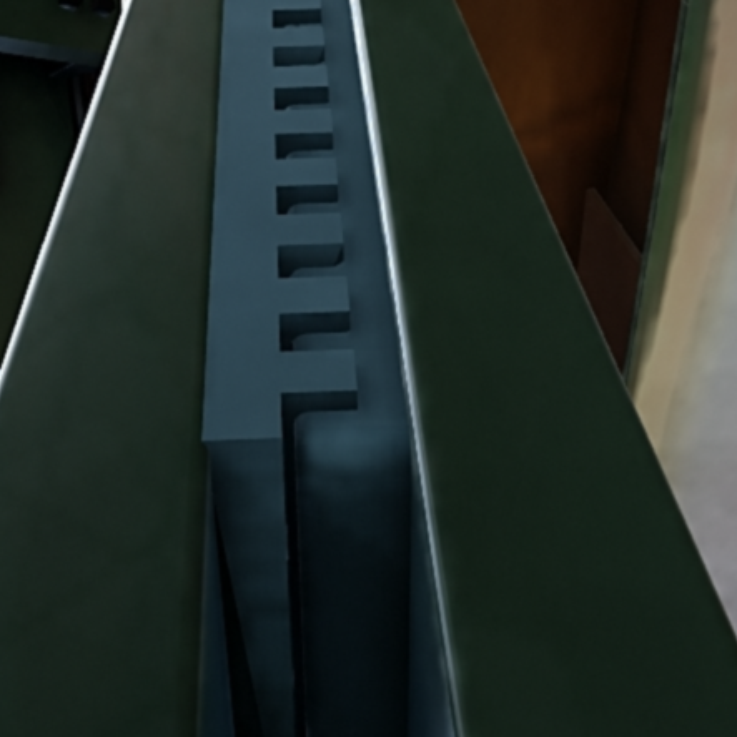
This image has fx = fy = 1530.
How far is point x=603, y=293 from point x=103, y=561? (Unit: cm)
Approximately 19.5 cm.
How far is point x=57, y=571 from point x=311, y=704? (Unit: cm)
Approximately 1.2 cm.
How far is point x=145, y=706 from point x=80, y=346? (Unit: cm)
Approximately 1.4 cm.
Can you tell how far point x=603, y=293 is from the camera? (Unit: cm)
Maybe 22.4 cm.
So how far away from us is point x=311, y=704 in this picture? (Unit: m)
I'd say 0.044 m.
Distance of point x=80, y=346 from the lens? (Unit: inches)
Looks like 1.6 in.
